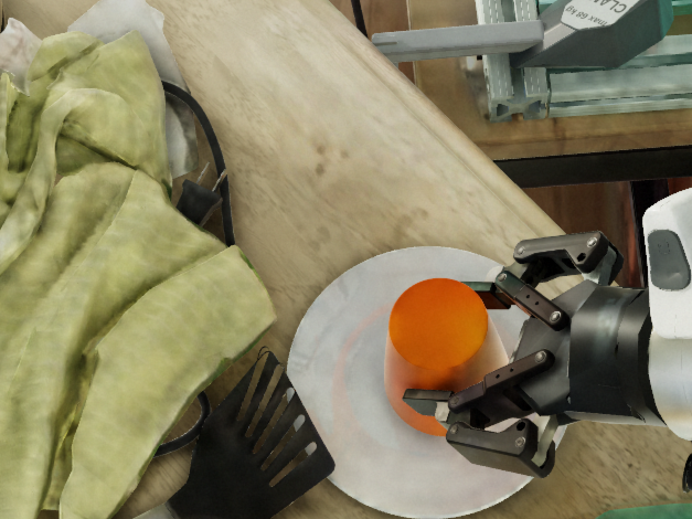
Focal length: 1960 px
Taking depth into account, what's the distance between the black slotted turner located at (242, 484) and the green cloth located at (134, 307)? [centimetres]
12.3 cm
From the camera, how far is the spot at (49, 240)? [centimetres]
114.4 cm
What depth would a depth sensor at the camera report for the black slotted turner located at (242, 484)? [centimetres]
115.3 cm
